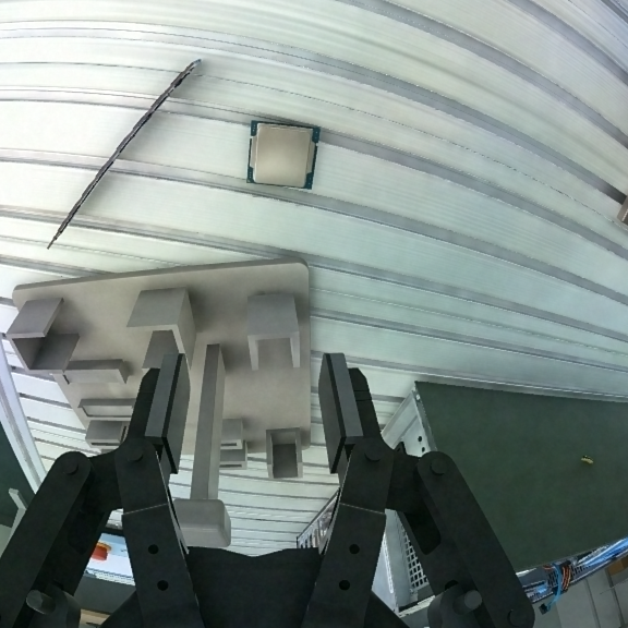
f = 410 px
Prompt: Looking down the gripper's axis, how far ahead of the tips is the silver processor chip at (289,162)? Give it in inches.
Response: approximately 4.7in

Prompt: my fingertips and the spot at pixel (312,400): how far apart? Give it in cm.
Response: approximately 21.2cm

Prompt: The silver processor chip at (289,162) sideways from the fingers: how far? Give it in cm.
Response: right by 1.9cm

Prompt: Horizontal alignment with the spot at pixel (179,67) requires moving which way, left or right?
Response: left

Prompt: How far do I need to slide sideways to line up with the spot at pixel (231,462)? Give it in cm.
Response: left by 2.1cm

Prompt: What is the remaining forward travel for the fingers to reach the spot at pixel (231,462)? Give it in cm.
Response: approximately 9.3cm

